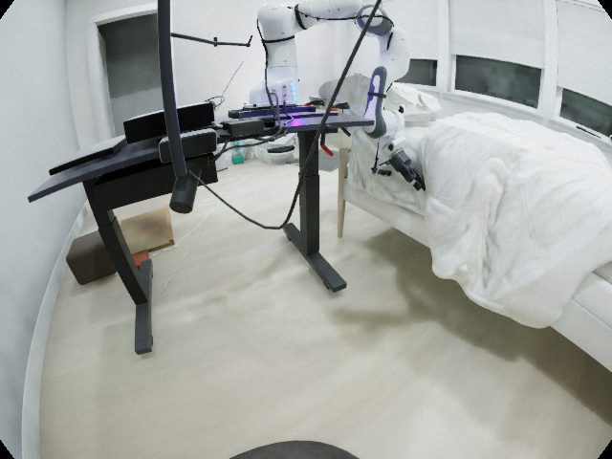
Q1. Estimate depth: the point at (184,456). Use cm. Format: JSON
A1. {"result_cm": 50}

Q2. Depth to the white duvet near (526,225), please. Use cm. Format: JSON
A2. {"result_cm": 57}

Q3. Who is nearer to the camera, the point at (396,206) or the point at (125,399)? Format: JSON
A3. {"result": "point at (125,399)"}

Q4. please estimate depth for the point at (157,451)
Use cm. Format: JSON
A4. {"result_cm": 49}

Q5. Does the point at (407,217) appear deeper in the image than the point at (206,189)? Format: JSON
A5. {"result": false}

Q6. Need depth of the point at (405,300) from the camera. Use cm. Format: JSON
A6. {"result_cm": 108}

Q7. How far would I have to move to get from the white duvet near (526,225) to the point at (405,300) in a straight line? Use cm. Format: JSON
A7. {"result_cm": 65}

